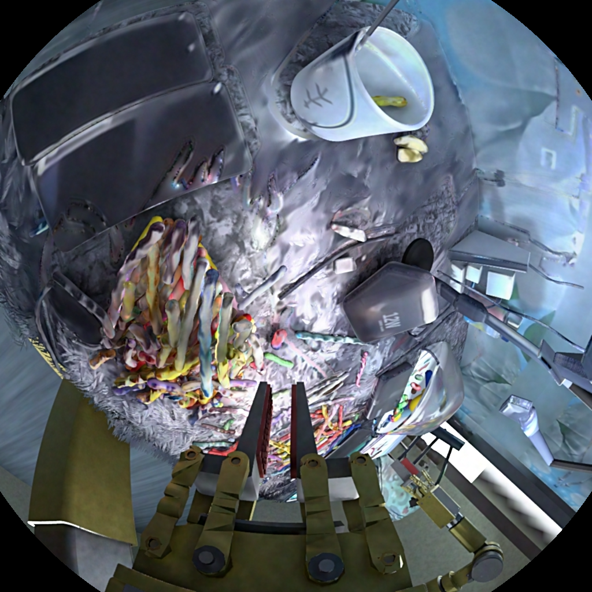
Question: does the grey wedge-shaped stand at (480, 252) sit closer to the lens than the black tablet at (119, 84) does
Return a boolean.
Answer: false

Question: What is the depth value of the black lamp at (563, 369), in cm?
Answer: ~7.3cm

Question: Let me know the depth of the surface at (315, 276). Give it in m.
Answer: ~0.231m

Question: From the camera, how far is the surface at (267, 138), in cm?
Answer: ~16.4cm

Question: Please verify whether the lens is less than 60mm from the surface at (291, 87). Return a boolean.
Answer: false

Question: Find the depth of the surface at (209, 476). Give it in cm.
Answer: ~7.9cm

